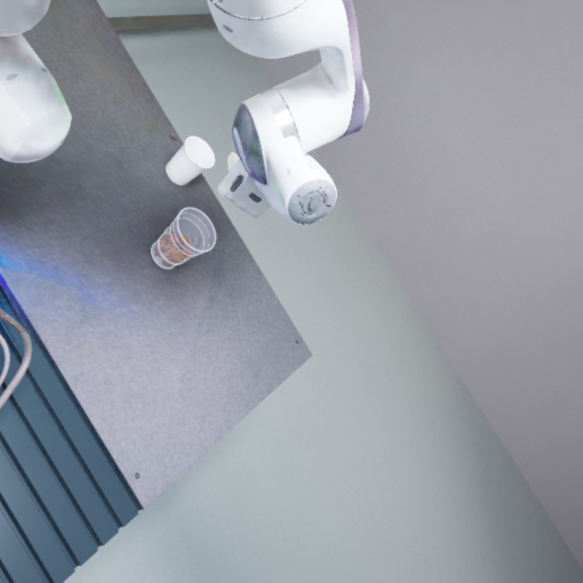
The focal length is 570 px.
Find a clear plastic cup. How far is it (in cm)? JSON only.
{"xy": [174, 251], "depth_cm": 113.3}
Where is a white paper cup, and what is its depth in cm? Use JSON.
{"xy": [197, 160], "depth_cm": 133.7}
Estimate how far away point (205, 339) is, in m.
1.19
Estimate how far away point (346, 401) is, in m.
2.66
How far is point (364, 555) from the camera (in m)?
2.34
